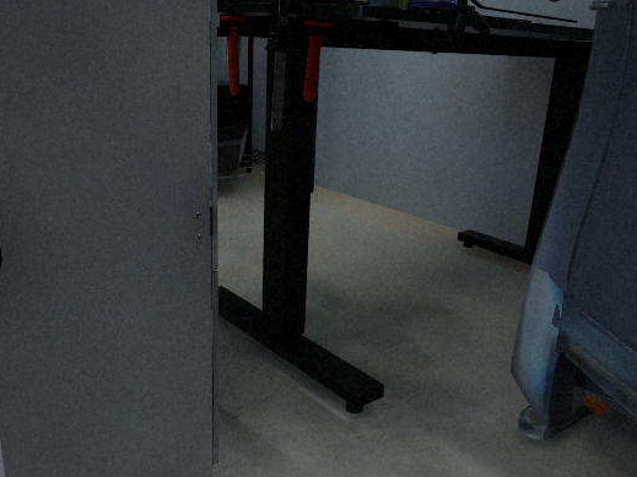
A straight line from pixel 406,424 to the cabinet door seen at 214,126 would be 66.8cm long.
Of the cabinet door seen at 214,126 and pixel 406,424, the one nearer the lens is the cabinet door seen at 214,126.
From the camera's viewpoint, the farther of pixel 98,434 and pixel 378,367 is pixel 378,367.
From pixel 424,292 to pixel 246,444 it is 83.5cm.
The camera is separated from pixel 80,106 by 72.6cm.
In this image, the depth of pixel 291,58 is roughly 120.2cm.
